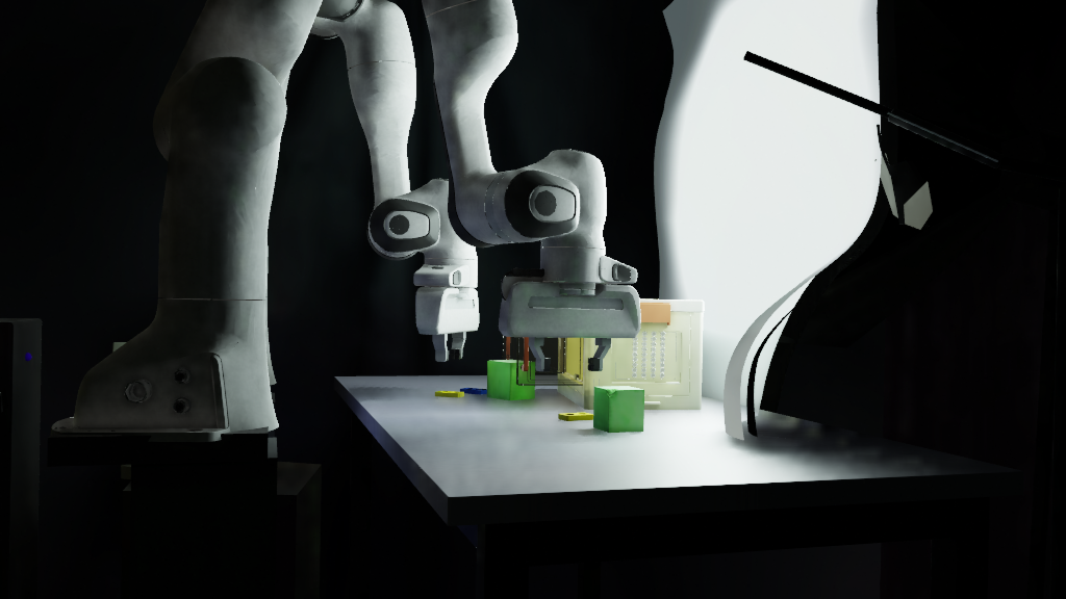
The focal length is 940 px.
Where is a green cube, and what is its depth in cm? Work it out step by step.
Location: (619, 410)
Opposite edges: (593, 409), (644, 409)
Span in pixels = 644 - 593 = 51 px
True span ≈ 6.7 cm
Distance from the camera = focal length · true span / span in pixels = 940 · 6.7 / 51 = 123.5 cm
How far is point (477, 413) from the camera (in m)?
1.348
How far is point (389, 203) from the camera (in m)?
1.501
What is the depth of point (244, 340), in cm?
98.3
